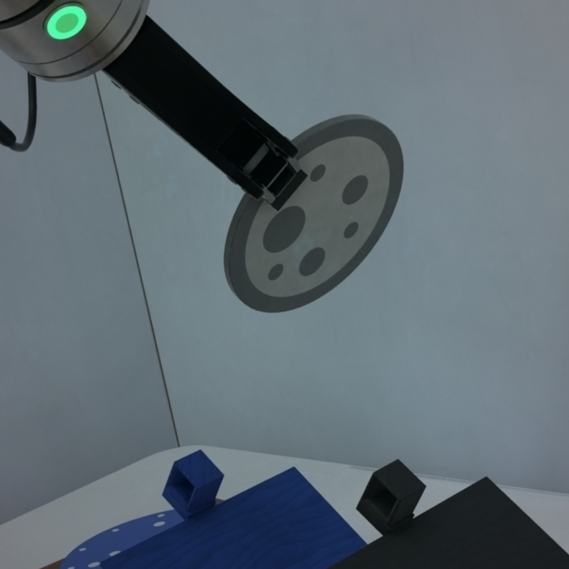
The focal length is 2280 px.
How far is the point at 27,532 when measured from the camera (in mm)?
1327

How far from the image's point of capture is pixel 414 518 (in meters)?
0.831

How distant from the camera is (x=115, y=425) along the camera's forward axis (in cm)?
141.3

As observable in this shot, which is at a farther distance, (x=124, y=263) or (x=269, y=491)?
(x=124, y=263)

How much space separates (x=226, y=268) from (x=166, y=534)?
0.358 feet

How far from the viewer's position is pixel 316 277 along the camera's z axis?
94.6 centimetres

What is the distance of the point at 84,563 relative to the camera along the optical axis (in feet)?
3.138

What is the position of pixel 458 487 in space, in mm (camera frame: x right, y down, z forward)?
(96, 111, 1251)

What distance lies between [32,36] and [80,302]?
2.176ft

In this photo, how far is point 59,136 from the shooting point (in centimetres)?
137.5

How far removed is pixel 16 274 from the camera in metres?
1.359

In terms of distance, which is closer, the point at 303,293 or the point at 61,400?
the point at 303,293

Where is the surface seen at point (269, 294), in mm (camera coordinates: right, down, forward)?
(-6, 4, 931)

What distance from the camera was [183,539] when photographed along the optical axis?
0.873 meters

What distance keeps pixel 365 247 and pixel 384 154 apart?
47mm

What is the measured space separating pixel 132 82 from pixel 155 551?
0.629 ft

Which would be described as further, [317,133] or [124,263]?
[124,263]
